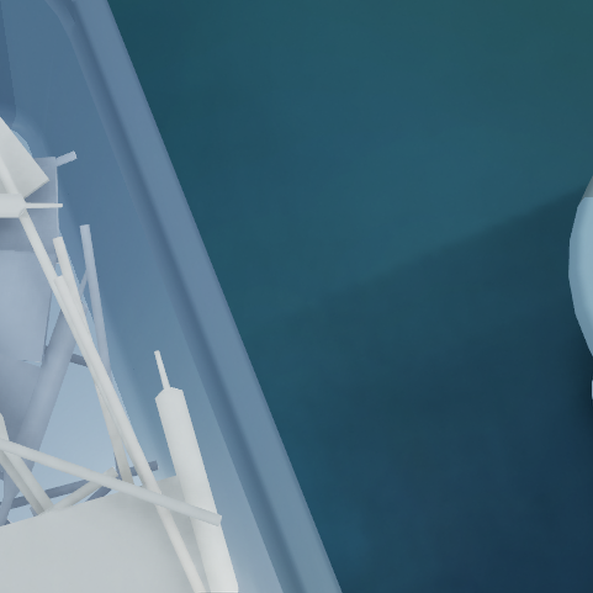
distance camera pixel (x=183, y=459)
(Unit: cm) Digits only.
16.3
I'd like the distance from the camera to pixel (x=96, y=557). (Unit: cm) Digits only.
16.2
How far back from the lens is pixel (x=134, y=506), in cm? Digits only.
16.3
Estimate the distance between the camera and pixel (x=74, y=332). (Unit: cm) Digits only.
17.2
How far is pixel (x=33, y=206) from pixel (x=74, y=307), in cm? Digits only.
1.7
Please report the distance between the lens and pixel (x=74, y=307). (Unit: cm) Digits only.
16.5
Estimate, in the real 3D scene, the distance from pixel (x=74, y=332) to pixel (x=183, y=459). (Unit: cm) Digits only.
2.3
